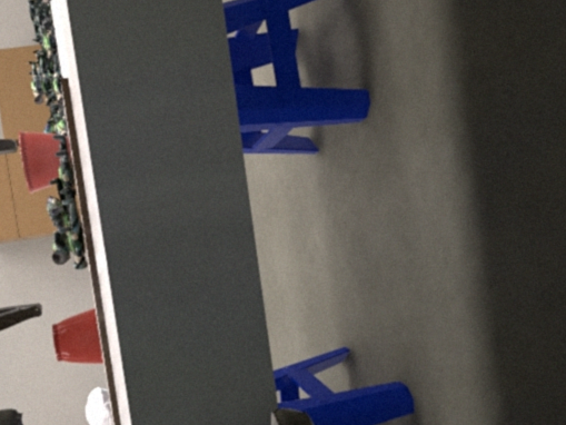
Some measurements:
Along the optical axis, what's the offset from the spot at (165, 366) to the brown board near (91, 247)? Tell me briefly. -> About 7.6 centimetres.
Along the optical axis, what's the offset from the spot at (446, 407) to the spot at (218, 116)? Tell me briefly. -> About -120.6 centimetres.
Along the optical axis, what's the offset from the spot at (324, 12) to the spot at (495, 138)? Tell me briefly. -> About -54.1 centimetres.
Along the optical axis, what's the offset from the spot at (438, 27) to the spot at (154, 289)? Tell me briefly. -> About -113.0 centimetres.
